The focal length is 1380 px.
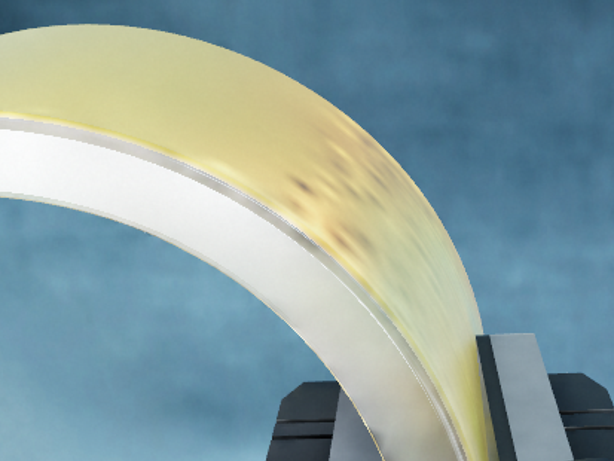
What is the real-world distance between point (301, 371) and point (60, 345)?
4.1 centimetres

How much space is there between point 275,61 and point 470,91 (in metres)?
0.032

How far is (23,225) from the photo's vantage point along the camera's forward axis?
23.3 cm

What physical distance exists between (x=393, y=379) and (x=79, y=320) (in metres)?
0.129

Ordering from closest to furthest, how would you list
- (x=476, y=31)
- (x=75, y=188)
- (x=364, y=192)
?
1. (x=75, y=188)
2. (x=364, y=192)
3. (x=476, y=31)

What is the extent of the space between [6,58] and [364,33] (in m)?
0.092

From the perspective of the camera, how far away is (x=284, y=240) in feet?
0.372

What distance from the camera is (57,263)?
234 millimetres

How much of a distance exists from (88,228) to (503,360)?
0.105 meters

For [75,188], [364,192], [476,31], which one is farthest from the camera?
[476,31]

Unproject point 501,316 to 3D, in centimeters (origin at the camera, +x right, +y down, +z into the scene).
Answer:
(3.3, 1.4, 23.1)

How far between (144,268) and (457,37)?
65 millimetres

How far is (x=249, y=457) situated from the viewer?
0.793 ft

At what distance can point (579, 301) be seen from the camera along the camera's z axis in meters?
0.230

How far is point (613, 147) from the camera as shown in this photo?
8.74 inches

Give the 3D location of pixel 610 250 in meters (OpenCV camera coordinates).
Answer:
(0.050, 0.003, 0.227)

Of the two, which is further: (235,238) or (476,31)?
(476,31)

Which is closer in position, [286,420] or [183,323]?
[286,420]

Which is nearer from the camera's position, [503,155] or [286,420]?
[286,420]

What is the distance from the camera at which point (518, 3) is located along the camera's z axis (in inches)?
8.54

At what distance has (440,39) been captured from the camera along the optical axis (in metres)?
0.219

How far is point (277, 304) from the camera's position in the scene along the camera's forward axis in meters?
0.115

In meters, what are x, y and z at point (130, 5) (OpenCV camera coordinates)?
(-0.028, -0.036, 0.222)
